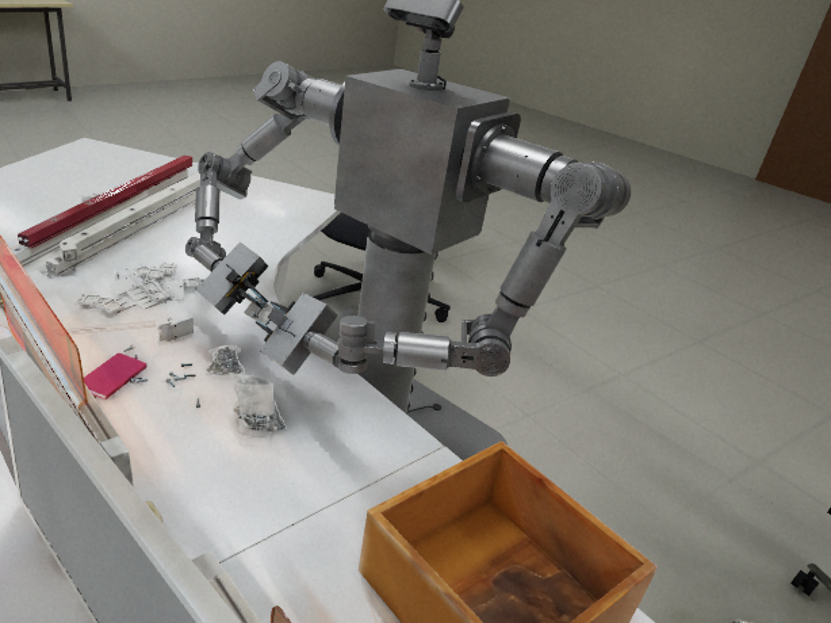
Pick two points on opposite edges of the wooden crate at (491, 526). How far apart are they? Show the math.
Physical span ~ 37.7 cm
Opposite edges: (364, 532), (614, 532)
Span in the image = 614 - 364 = 250 px
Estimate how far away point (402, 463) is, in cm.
127.9
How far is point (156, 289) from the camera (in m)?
1.749
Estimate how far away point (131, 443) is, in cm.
126.9
